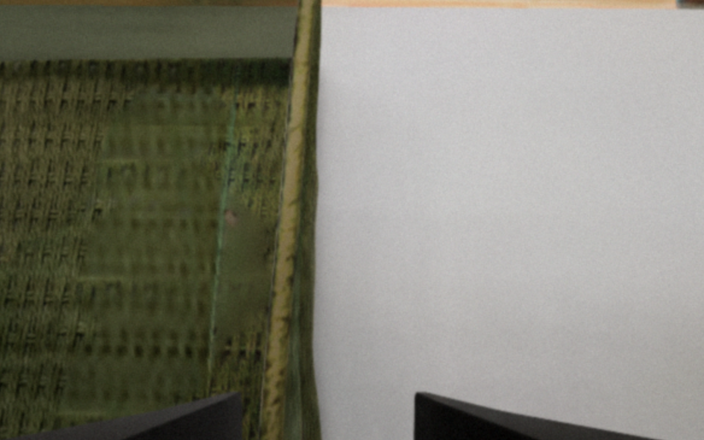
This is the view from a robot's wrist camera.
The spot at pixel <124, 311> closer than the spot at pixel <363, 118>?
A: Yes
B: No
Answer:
A
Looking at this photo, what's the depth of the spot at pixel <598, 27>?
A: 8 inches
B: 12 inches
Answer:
B
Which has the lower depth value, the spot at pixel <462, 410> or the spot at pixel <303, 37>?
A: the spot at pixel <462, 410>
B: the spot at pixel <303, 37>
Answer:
A
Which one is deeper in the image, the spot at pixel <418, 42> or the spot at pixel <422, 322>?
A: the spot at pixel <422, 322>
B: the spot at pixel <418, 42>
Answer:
B
